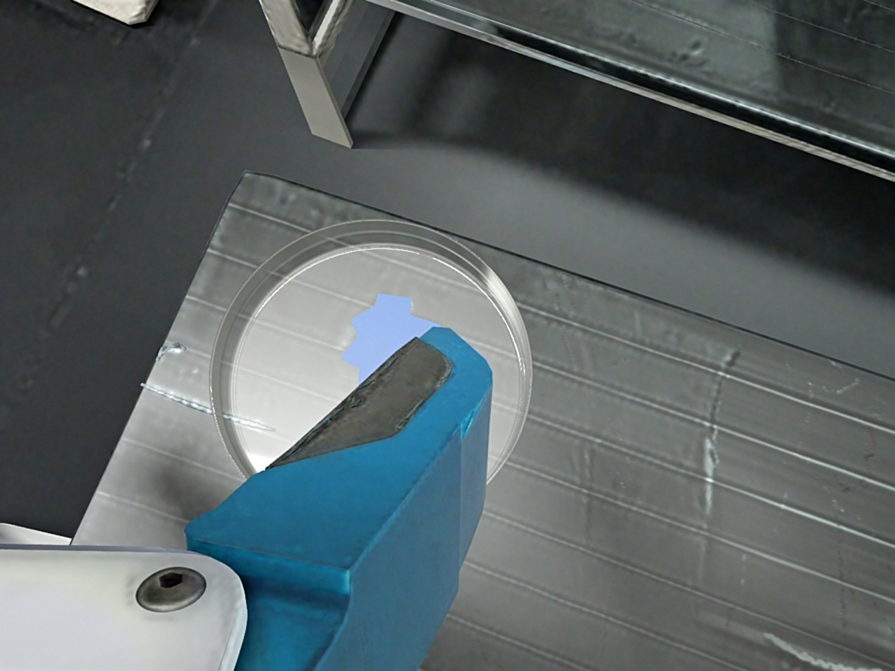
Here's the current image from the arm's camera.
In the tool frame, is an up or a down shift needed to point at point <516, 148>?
down
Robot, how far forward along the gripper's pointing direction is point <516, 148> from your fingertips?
~0.274 m
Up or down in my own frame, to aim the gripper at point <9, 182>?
down
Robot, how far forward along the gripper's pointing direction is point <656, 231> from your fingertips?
~0.248 m
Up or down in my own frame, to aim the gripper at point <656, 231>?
down
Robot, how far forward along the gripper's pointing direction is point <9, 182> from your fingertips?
~0.251 m
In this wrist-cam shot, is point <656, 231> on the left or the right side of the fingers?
right
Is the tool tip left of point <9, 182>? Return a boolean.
false
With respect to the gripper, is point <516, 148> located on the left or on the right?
right
